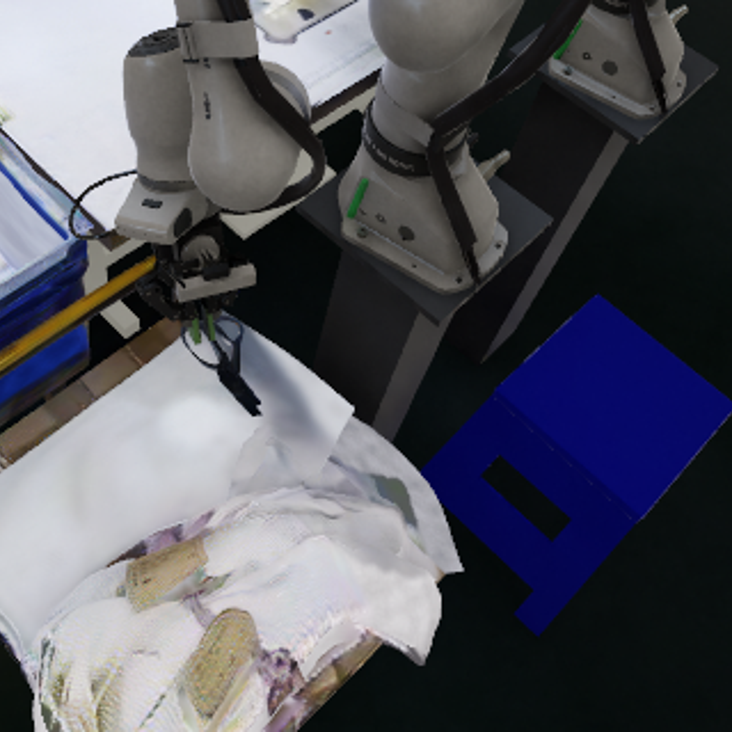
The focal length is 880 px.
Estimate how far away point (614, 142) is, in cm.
139.2
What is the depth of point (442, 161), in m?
0.955
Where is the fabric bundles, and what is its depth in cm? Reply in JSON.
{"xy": [94, 666], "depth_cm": 94.1}
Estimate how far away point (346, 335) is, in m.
1.312
